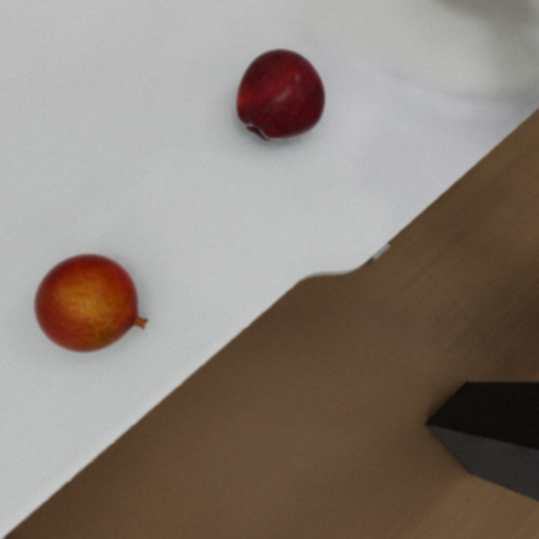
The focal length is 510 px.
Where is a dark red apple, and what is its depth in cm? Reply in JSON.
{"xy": [272, 83], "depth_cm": 40.2}
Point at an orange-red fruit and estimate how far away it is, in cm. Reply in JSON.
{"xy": [73, 317], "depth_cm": 34.2}
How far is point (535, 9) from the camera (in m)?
0.52
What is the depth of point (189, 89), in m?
0.47
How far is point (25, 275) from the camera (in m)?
0.41
